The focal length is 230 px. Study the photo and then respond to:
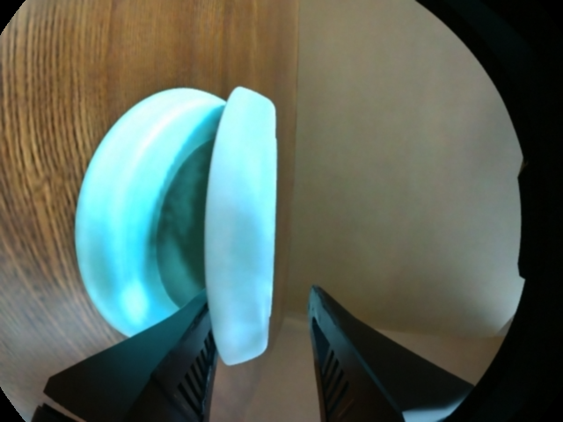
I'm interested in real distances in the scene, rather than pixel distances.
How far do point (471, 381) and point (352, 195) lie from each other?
0.688 m

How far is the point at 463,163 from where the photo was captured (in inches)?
12.50

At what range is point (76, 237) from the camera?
6.8 centimetres

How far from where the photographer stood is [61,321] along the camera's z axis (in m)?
0.059

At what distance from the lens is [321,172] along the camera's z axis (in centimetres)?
41.6

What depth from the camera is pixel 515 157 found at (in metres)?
0.265

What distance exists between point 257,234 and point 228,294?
0.073ft

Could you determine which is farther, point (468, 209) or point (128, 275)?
point (468, 209)

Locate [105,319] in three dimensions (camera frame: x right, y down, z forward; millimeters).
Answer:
(-92, 57, 85)

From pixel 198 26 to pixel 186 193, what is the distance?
11.2 centimetres

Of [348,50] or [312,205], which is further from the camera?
[312,205]

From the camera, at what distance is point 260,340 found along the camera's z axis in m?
0.088

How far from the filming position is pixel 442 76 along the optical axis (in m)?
0.265

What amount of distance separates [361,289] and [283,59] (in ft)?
1.685

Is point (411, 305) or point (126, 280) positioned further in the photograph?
point (411, 305)

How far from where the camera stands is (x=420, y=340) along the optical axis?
1.715 ft

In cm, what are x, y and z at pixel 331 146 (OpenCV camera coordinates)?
(8.8, -11.4, 38.7)
